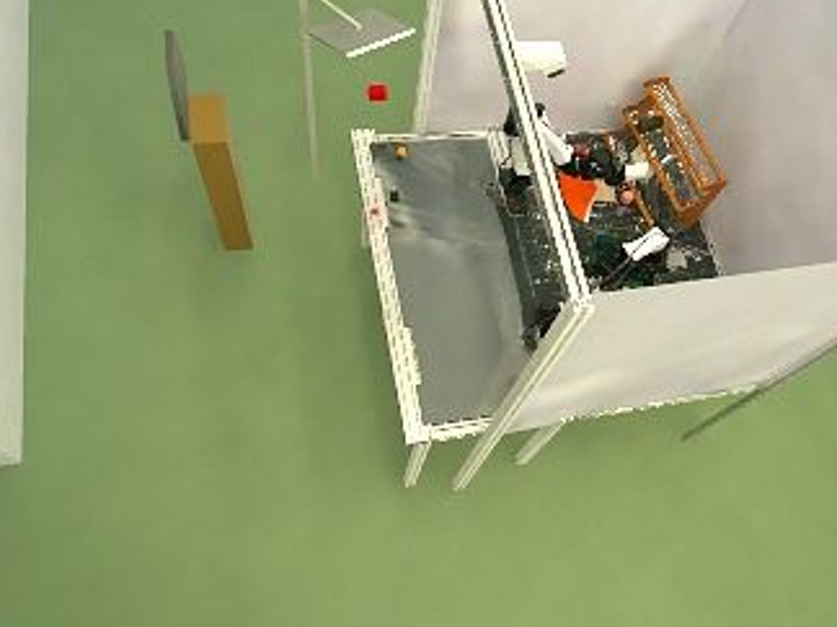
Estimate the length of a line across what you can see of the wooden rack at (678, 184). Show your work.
Real size ≈ 52.8 cm
Edge pixels: (631, 105), (697, 220)
Apparent size = √((697 − 631)² + (220 − 105)²) = 133 px
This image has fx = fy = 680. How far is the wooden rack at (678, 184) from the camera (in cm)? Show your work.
Depth = focal length × real size ÷ apparent size = 680 × 52.8 ÷ 133 = 270.0 cm
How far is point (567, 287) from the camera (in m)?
1.339
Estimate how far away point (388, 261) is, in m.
2.383
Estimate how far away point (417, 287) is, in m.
2.367
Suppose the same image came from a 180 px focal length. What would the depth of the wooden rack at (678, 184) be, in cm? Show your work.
Depth = focal length × real size ÷ apparent size = 180 × 52.8 ÷ 133 = 71.5 cm
